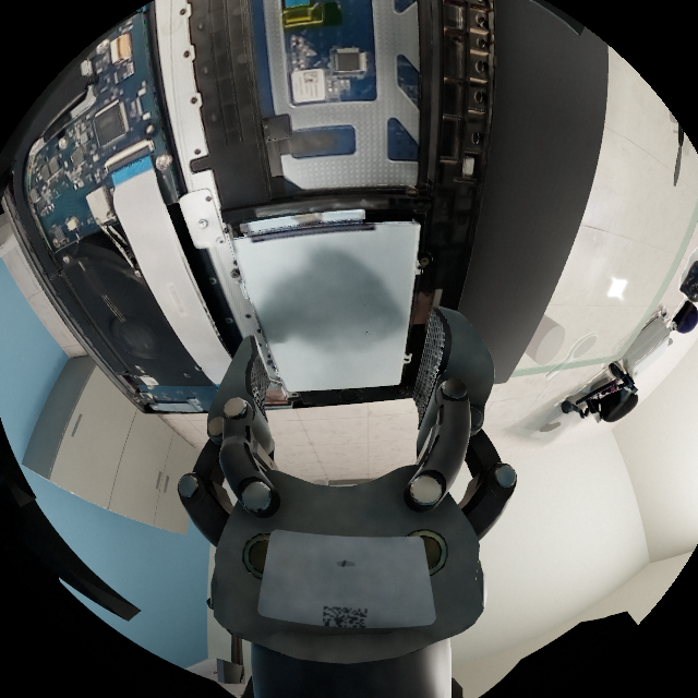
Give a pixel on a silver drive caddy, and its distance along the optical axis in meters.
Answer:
(357, 307), 0.123 meters

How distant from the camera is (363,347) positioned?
0.471 feet

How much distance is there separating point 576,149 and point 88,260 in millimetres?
238

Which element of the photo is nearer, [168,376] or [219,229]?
[219,229]

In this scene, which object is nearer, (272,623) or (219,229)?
(272,623)

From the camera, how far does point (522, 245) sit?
11.5 cm

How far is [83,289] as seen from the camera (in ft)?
0.320

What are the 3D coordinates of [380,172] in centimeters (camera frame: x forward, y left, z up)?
(8.6, -1.1, 6.4)

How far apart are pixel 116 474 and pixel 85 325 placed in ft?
5.961

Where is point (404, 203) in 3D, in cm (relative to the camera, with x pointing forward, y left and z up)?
(9.1, -2.0, 5.4)

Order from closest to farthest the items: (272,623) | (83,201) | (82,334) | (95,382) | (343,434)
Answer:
(272,623) < (83,201) < (82,334) < (95,382) < (343,434)

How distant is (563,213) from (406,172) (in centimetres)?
8.9

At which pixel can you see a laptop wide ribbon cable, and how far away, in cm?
(139, 213), 7.7 cm

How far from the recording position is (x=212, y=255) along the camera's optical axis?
4.14 inches

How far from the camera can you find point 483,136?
72 mm

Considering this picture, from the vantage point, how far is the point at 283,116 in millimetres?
67

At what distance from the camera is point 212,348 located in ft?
0.447

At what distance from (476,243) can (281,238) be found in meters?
0.089

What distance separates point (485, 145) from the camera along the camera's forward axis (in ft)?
0.242
